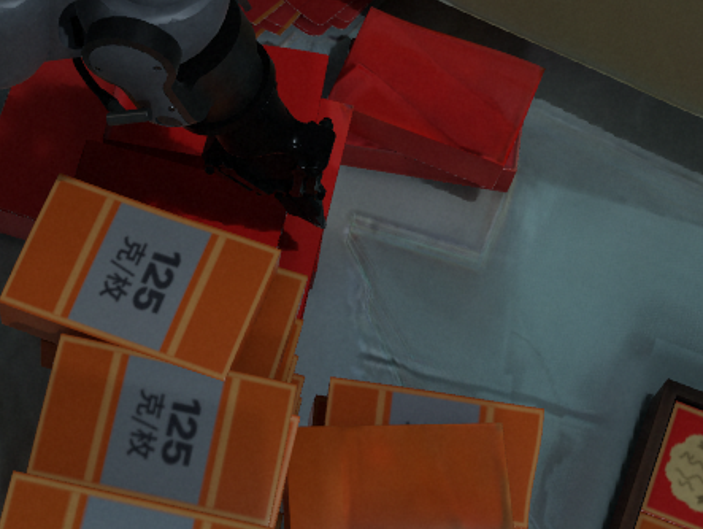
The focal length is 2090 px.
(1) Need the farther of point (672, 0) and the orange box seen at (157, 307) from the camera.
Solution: point (672, 0)
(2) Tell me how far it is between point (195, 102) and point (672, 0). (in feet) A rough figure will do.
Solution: roughly 2 ft
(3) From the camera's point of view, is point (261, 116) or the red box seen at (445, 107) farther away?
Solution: the red box seen at (445, 107)
